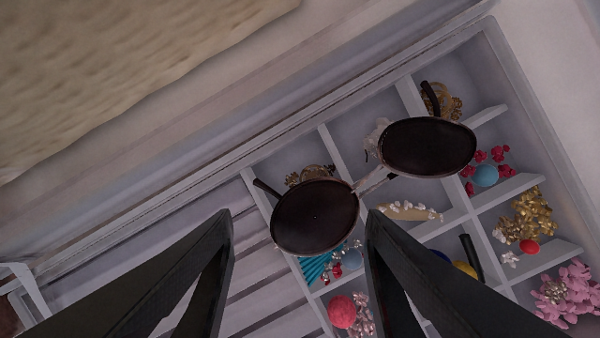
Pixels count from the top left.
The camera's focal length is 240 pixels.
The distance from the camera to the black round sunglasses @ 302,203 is 12 centimetres.
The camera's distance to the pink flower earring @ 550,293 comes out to 14 centimetres.
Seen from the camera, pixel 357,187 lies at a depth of 12 centimetres.
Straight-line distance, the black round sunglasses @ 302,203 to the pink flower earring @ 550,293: 16 centimetres.
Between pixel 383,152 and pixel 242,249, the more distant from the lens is pixel 242,249.
